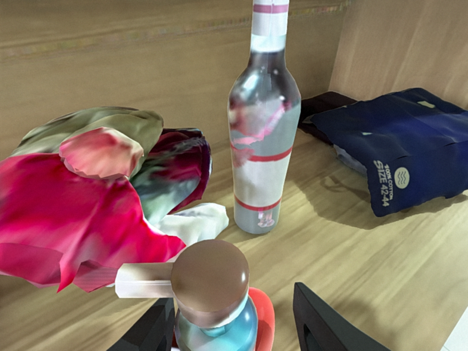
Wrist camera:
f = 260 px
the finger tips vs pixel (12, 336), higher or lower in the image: higher
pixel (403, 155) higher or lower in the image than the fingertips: higher
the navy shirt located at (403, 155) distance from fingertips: 14 inches
